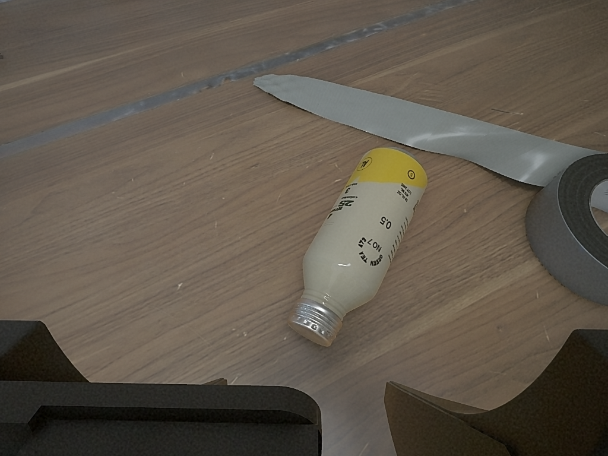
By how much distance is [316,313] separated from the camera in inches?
10.21

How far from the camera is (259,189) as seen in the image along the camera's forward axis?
368 mm

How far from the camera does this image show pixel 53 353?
5.4cm

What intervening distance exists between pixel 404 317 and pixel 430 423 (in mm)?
221

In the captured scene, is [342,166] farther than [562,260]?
Yes

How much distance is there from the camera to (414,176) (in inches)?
12.12

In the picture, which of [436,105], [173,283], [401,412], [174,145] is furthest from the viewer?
[436,105]

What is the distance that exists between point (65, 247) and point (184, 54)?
278 millimetres

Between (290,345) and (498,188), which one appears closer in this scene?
(290,345)

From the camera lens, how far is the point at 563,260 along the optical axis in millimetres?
316

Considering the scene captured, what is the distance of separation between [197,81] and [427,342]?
38.5 centimetres

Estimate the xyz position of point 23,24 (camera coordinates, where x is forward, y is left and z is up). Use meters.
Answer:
(0.472, 0.369, 0.268)

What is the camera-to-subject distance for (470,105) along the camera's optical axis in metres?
0.43

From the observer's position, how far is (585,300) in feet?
1.07

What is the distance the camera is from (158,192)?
36.3 centimetres

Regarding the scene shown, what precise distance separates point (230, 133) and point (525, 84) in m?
0.37

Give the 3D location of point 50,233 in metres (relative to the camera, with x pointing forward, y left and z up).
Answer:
(0.338, 0.239, -0.005)
